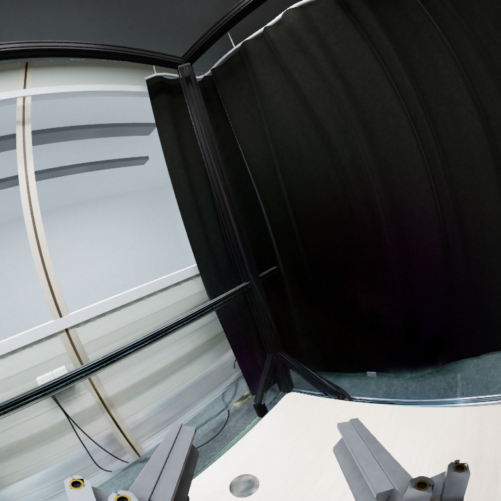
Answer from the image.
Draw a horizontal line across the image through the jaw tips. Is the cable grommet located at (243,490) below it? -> yes
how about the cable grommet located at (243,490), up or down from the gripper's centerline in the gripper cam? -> down
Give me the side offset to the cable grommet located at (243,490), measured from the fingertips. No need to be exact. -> left by 2 cm
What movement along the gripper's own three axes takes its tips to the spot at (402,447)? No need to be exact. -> right by 23 cm, down by 19 cm and forward by 16 cm
